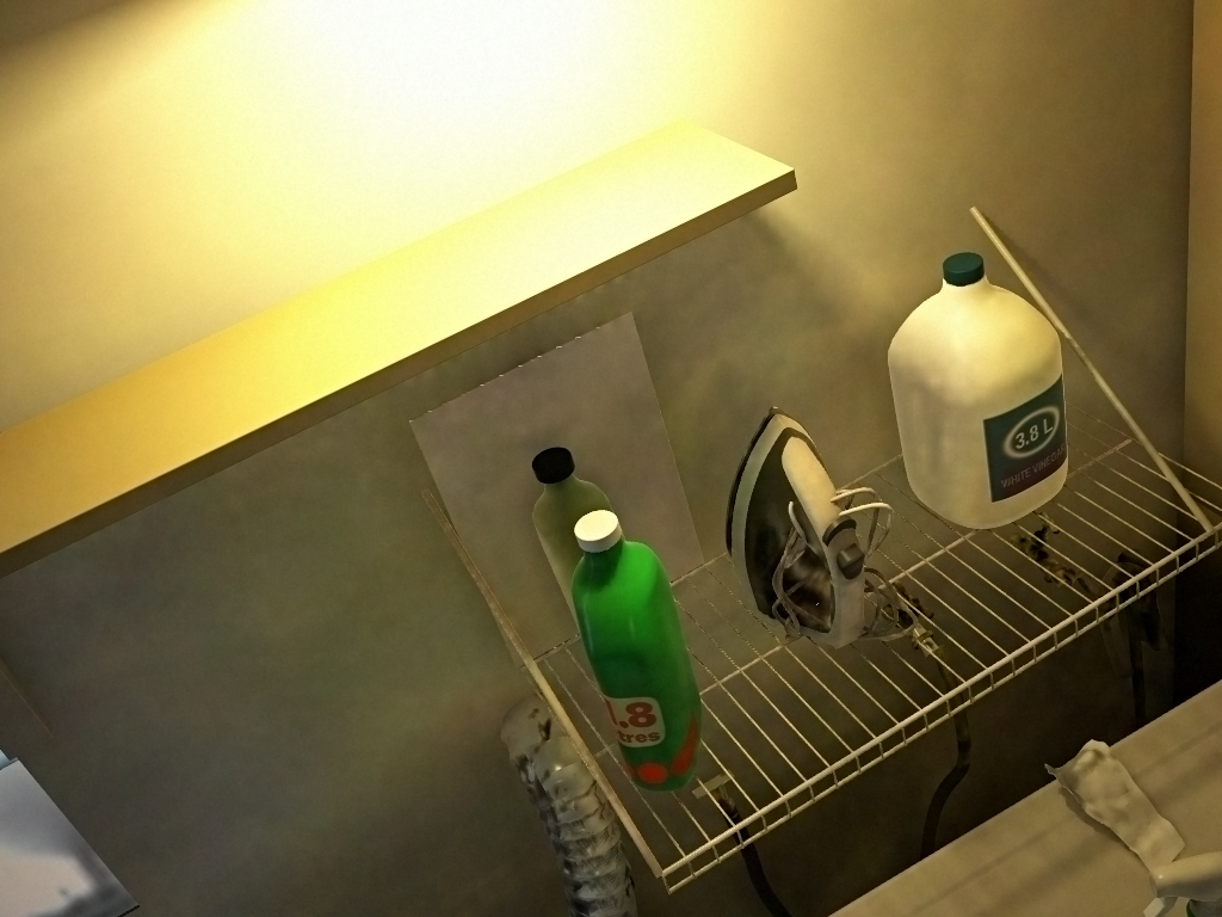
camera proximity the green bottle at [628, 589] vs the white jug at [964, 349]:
green bottle
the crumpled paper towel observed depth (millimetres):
1294
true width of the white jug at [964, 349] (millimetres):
164
